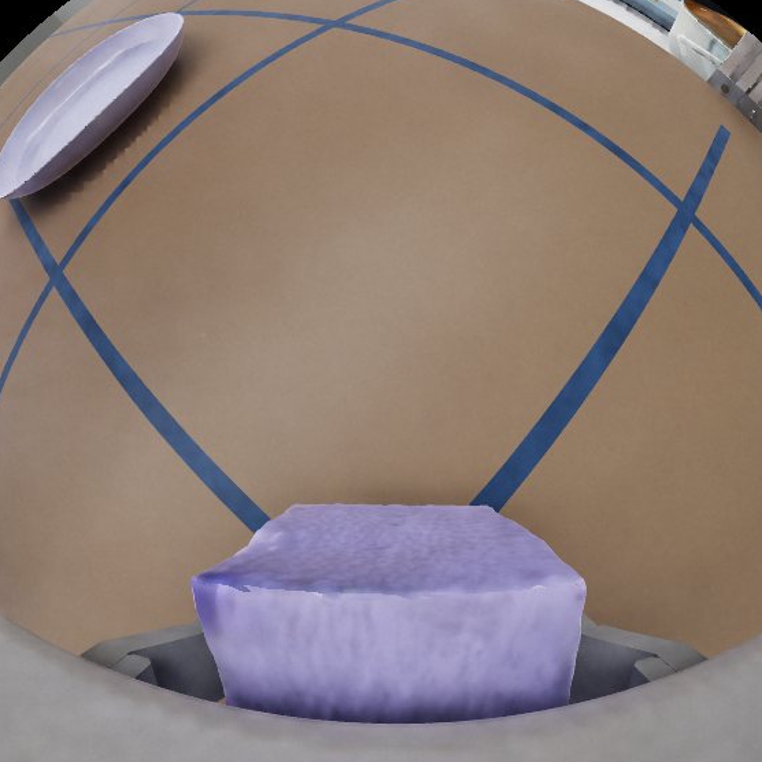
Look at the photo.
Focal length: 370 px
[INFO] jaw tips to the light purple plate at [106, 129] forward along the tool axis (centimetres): 3.9
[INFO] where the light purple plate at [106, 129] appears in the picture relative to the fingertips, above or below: above
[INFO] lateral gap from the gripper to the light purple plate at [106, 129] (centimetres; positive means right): -18.2
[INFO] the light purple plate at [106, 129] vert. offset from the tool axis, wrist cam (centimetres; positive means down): -24.3
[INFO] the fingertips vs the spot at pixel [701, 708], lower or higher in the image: higher
